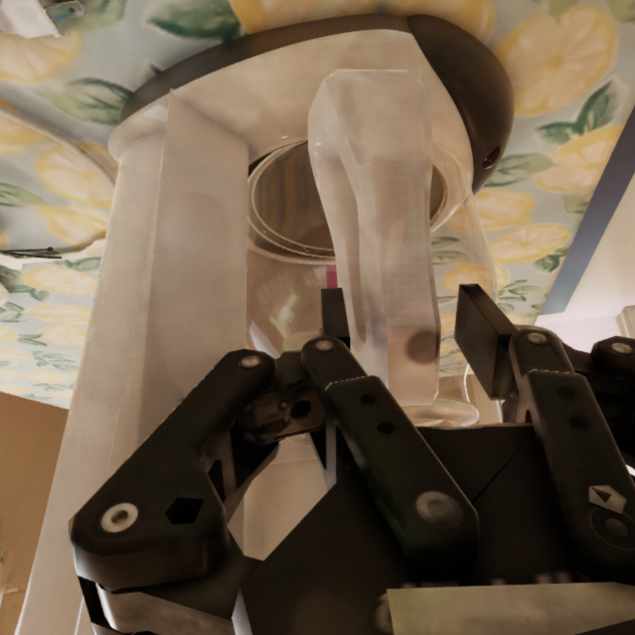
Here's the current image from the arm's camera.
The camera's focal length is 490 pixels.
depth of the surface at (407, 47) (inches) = 9.1
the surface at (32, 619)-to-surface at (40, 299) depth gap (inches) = 13.9
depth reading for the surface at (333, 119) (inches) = 6.9
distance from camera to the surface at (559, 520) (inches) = 3.0
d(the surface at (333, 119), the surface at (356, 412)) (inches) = 4.8
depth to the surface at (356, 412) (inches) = 3.7
